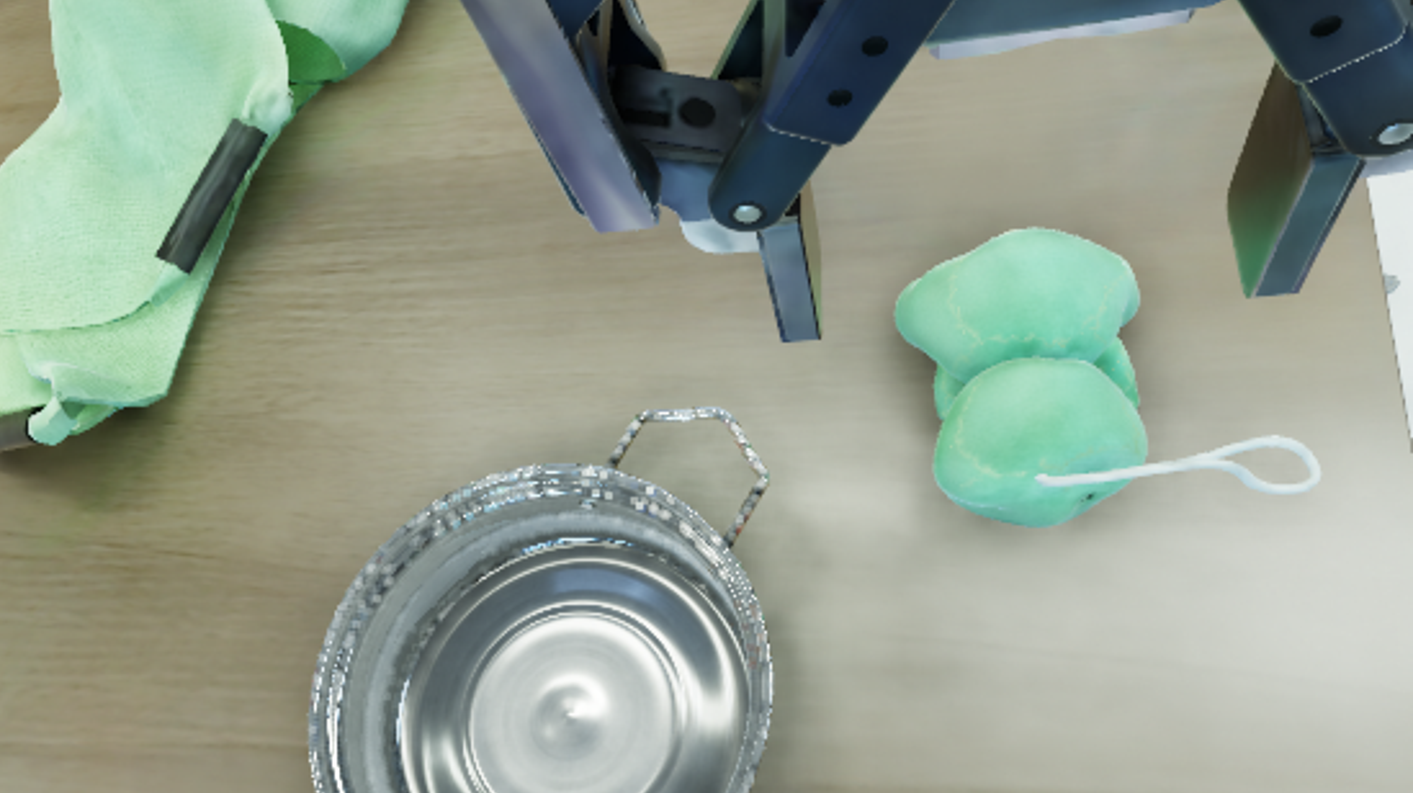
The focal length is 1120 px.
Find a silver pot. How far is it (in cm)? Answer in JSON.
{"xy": [549, 729], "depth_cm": 25.4}
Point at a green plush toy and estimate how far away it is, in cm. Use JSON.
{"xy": [1074, 413], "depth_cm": 21.8}
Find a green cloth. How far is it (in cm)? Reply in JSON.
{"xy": [52, 266], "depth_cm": 35.7}
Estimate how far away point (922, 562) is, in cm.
24.7
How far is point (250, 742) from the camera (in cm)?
27.7
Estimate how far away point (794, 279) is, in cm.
18.7
